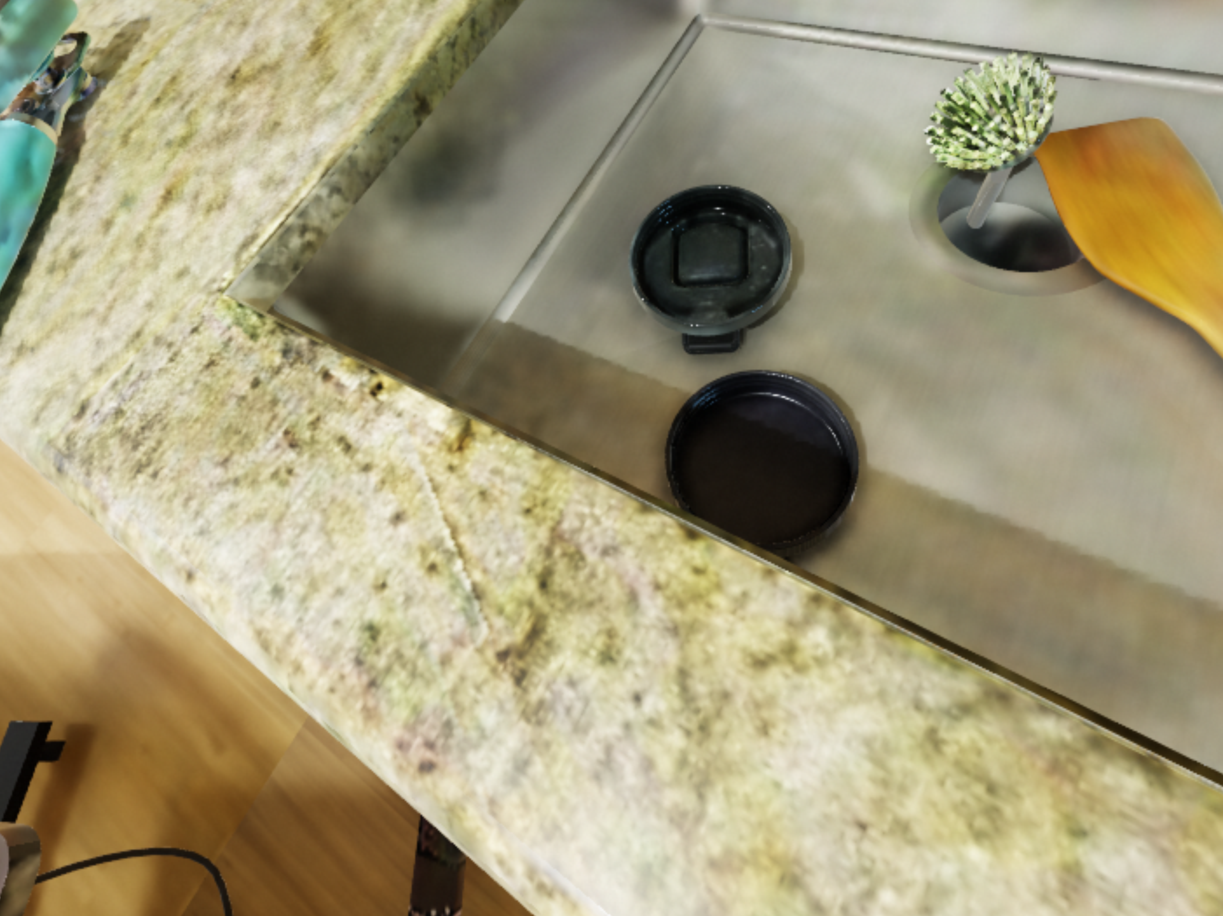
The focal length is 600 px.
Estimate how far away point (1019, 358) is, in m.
0.32
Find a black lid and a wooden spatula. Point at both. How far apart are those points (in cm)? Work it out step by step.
Black lid: pixel (772, 456), depth: about 31.7 cm
Wooden spatula: pixel (1110, 189), depth: about 33.1 cm
Difference in the image plane: about 23.9 cm
Depth difference = 33.1 - 31.7 = 1.4 cm
Distance = sqrt(difference in the image plane^2 + depth difference^2) = sqrt(23.9^2 + 1.4^2) = 23.9 cm
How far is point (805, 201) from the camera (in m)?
0.39
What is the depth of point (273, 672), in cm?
16.8
